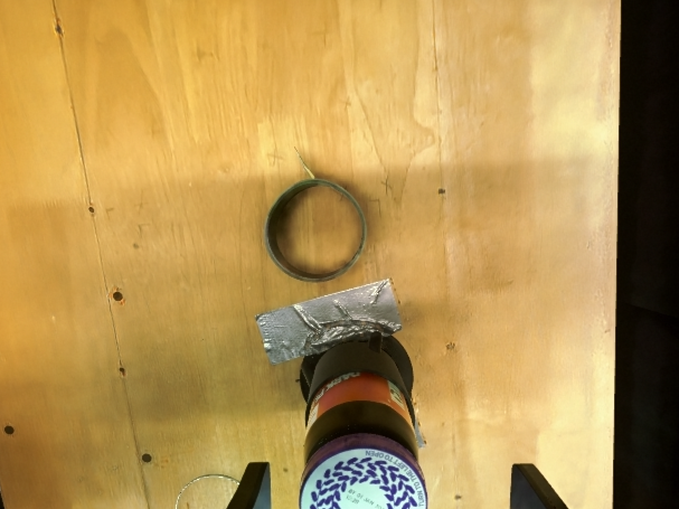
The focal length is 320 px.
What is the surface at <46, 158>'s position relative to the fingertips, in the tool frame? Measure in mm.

272 mm to the left, 150 mm up, 164 mm forward

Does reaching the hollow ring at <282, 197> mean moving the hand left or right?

Left

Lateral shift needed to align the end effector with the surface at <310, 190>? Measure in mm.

47 mm to the left

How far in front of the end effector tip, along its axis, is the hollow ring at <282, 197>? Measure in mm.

135 mm

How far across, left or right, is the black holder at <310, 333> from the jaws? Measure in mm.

49 mm to the left

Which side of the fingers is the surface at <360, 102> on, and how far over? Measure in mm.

5 mm to the left

